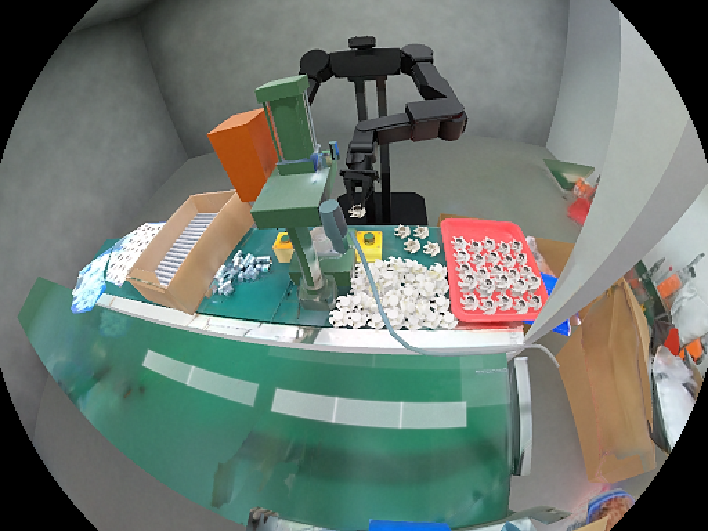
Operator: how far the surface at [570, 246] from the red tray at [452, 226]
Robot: 93.1 cm
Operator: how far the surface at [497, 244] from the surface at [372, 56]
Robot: 79.5 cm
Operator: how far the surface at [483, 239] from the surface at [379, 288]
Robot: 37.1 cm
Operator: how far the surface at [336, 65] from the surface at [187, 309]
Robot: 97.9 cm
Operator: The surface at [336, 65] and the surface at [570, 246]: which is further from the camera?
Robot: the surface at [570, 246]
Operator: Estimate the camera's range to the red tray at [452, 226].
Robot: 72.4 cm
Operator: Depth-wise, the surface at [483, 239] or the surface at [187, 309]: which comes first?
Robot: the surface at [187, 309]
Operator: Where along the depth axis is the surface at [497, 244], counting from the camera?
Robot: 67.5 cm
